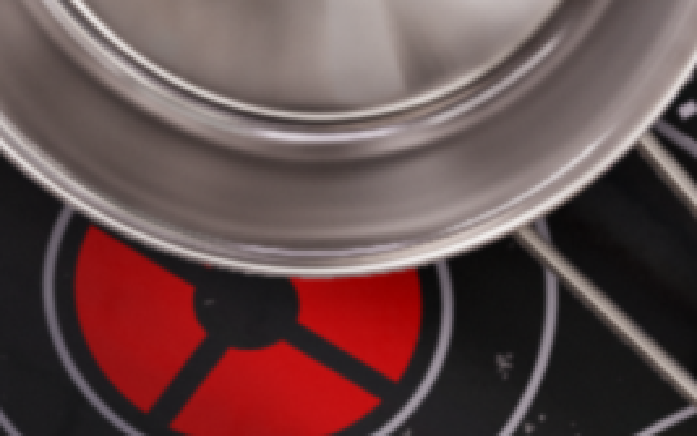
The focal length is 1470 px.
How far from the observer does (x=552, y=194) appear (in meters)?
0.179

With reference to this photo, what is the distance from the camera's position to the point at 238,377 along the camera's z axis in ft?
0.744

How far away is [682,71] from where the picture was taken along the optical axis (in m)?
0.171

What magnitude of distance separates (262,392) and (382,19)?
0.064 meters

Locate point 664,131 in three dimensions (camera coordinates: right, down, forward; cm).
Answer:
(4.4, -1.2, 20.6)

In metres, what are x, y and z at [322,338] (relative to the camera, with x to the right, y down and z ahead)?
(-0.004, 0.018, 0.223)

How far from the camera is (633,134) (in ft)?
0.572

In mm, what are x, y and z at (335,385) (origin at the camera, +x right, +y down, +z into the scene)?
(-2, 26, 227)

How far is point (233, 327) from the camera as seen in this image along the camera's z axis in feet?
0.731

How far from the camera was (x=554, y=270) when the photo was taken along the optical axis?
0.604 feet

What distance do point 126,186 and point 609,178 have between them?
0.069m

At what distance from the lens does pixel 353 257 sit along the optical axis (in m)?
0.184

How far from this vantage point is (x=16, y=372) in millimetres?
228

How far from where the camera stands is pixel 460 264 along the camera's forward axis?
0.711ft
